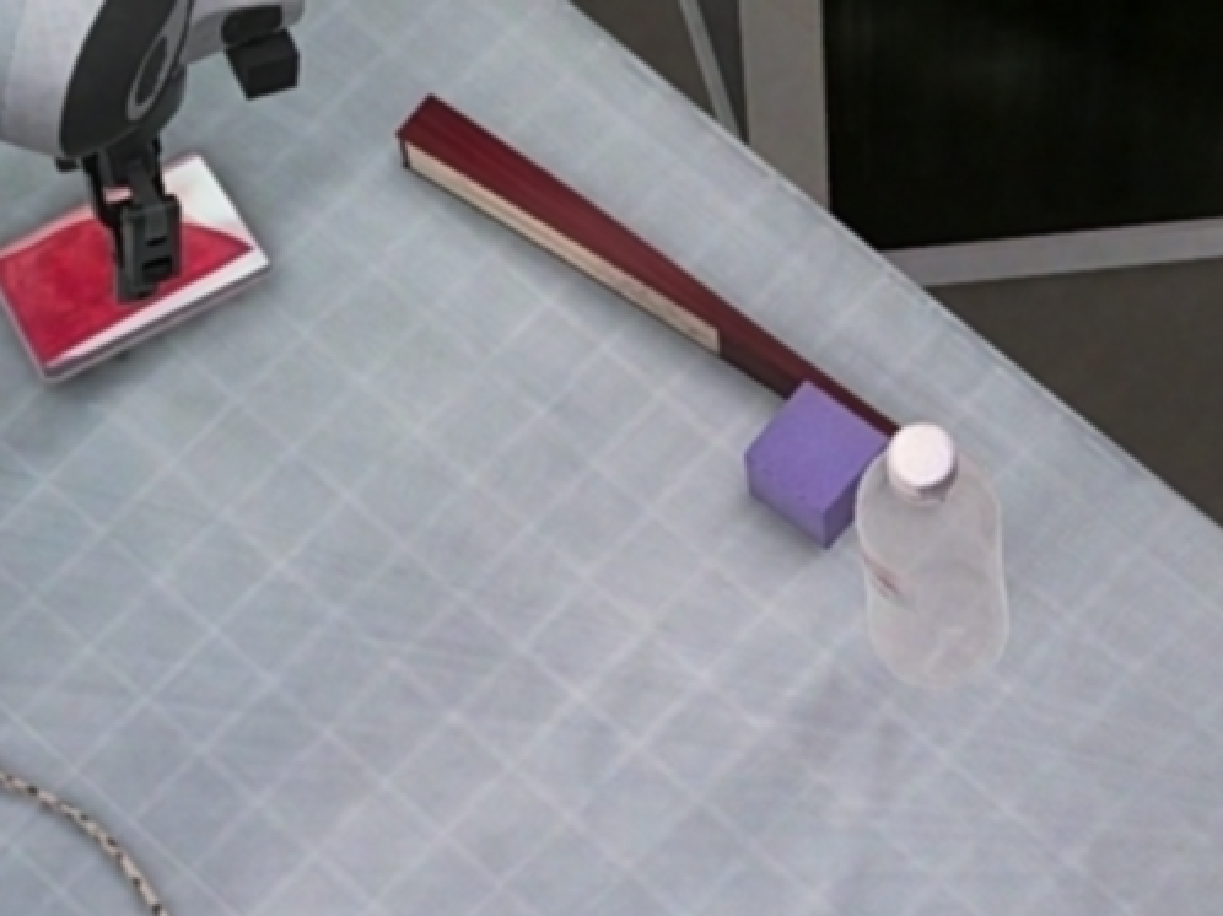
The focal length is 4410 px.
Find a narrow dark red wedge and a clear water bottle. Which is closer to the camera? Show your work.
Narrow dark red wedge: pixel (467, 158), depth ≈ 220.5 cm
Clear water bottle: pixel (946, 548), depth ≈ 198.1 cm
Compare the depths: 198.1 < 220.5
Closer: clear water bottle
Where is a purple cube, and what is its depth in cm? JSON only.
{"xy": [782, 462], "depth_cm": 213.6}
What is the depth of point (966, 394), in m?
2.200
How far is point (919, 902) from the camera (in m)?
2.115
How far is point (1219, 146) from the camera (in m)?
2.862
